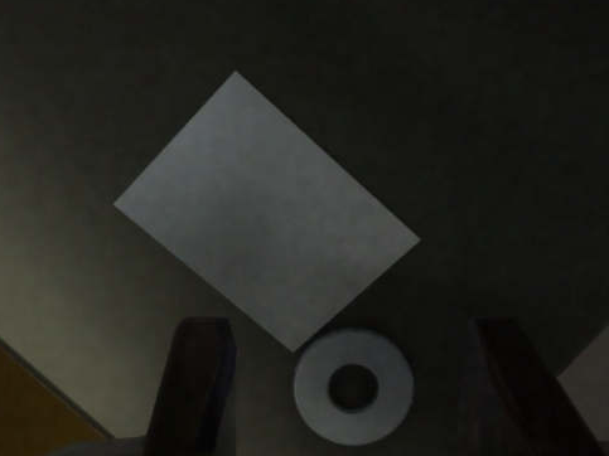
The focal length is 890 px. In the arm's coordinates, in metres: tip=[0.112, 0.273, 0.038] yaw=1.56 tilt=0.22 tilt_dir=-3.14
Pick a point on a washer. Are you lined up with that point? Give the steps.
Washer: at (368, 426)
Spot straight below the gripper: (337, 337)
Gap right in the image ≈ 0.005 m
Gap up in the image ≈ -0.015 m
Image right, in the arm's axes = (cos(yaw), sin(yaw)) = (cos(1.56), sin(1.56)) = (0.011, 1.000)
Image up, in the arm's axes = (-sin(yaw), cos(yaw)) = (-1.000, 0.011)
Move = gap right × image right + gap up × image up = 0.005 × (0.011, 1.000) + (-0.015) × (-1.000, 0.011) = (0.015, 0.005) m
Goal = tip + move = (0.112, 0.273) + (0.015, 0.005) = (0.127, 0.278) m
Length of the move = √(0.015² + 0.005²) = 0.016 m
Lined up (within 0.02 m)? 0.016 < 0.02, so yes
